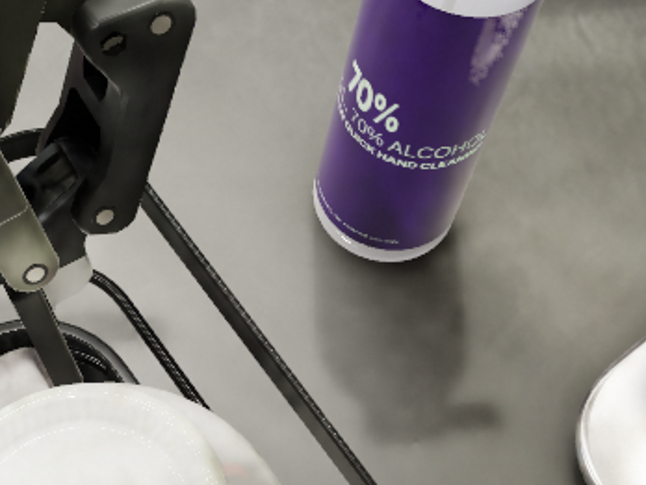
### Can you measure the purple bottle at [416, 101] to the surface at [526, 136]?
Approximately 12.1 cm.

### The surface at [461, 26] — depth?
Approximately 43.3 cm.

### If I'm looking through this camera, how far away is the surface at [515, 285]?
Approximately 54.7 cm.

